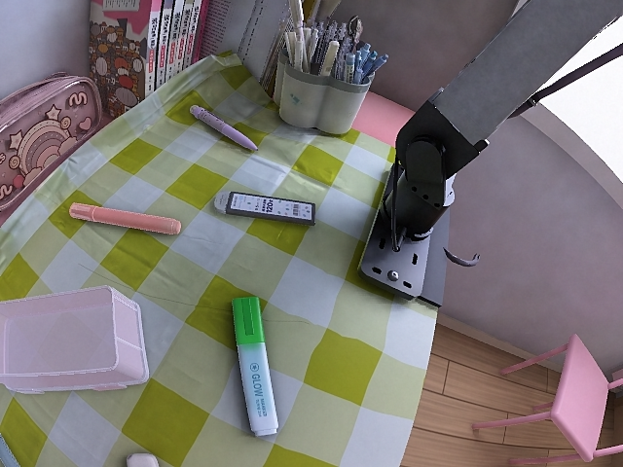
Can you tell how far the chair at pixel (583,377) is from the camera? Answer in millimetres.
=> The camera is 571 mm from the chair at pixel (583,377).
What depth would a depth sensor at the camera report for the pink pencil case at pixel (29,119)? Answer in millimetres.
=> It's roughly 195 mm from the lens.
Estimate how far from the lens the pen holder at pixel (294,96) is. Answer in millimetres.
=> Roughly 354 mm from the viewpoint.
